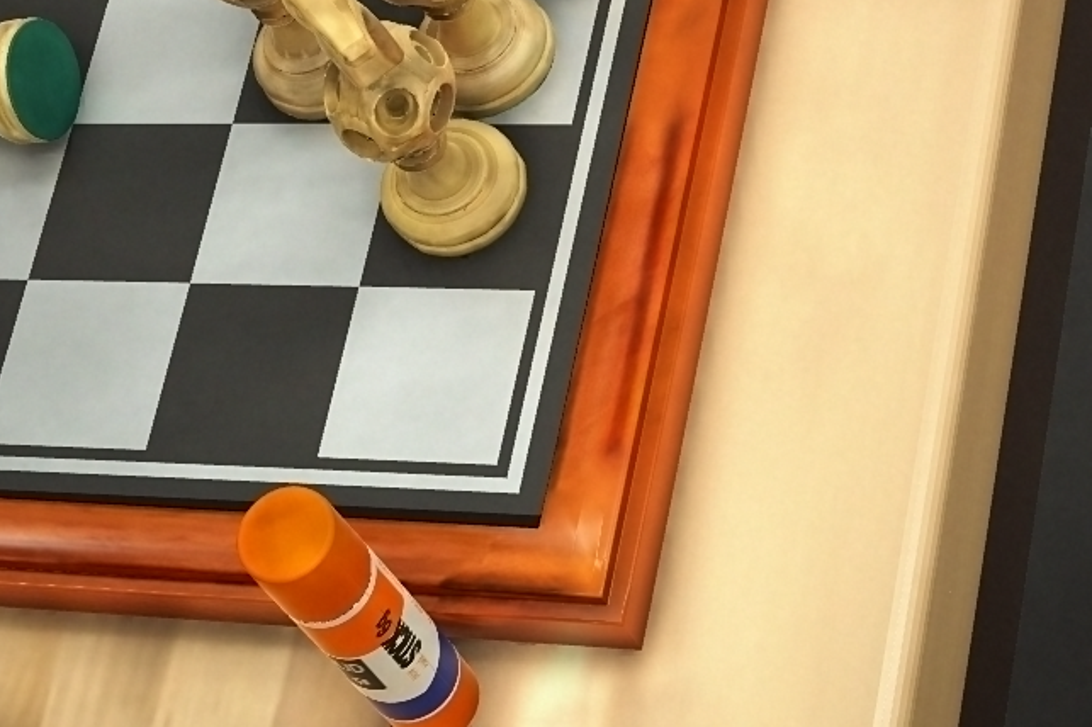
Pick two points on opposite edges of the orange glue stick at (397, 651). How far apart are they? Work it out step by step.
Physical size ≈ 2.0 cm
Edge pixels: (356, 689), (432, 620)
Size in the image = √((432 − 356)² + (689 − 620)²) = 103 px
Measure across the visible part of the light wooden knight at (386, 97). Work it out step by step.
Physical size ≈ 2.7 cm
Edge pixels: (336, 134), (448, 54)
Size in the image = √((448 − 336)² + (134 − 54)²) = 138 px
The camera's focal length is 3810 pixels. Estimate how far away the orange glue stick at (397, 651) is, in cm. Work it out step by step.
Distance = focal length × physical size ÷ size in the image = 3810 × 2.0 ÷ 103 = 74.0 cm
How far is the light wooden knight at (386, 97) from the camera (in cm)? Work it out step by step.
Distance = focal length × physical size ÷ size in the image = 3810 × 2.7 ÷ 138 = 74.5 cm
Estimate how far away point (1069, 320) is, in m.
1.885
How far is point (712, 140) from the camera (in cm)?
79.4
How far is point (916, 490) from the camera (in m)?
0.750
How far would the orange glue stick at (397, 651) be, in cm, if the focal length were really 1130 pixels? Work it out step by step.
Distance = focal length × physical size ÷ size in the image = 1130 × 2.0 ÷ 103 = 21.9 cm
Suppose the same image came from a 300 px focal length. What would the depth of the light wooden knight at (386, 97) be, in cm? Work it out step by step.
Distance = focal length × physical size ÷ size in the image = 300 × 2.7 ÷ 138 = 5.9 cm
